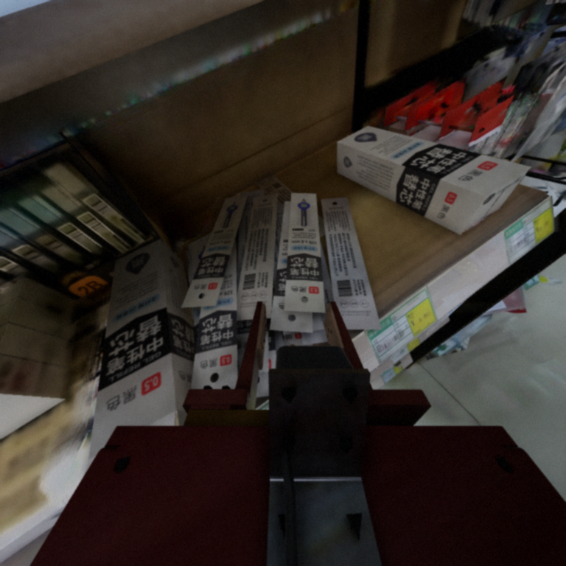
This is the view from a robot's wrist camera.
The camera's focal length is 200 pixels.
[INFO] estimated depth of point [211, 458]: 0.063 m
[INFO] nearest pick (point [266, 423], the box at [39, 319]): point [266, 423]
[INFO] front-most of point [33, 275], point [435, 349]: point [33, 275]
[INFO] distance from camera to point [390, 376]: 0.610 m
